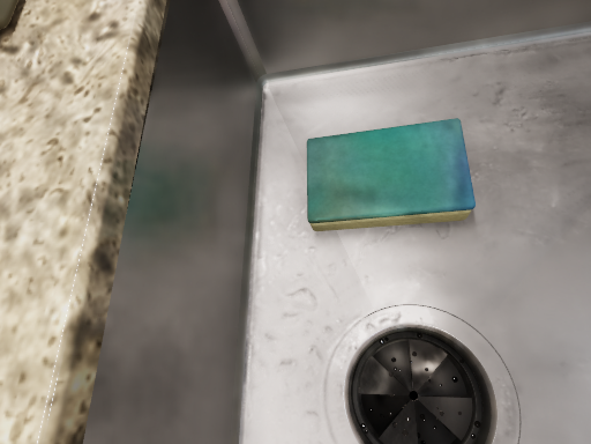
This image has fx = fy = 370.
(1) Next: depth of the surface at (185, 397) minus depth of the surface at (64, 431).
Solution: 72 mm
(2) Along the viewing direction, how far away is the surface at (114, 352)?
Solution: 136 mm
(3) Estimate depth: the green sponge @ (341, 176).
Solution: 261 mm
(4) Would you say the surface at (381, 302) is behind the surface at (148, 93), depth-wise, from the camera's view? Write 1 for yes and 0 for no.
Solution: 1
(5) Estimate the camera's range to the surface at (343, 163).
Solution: 264 mm
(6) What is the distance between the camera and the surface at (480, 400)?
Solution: 236 mm
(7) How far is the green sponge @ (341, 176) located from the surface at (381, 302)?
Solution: 92 mm
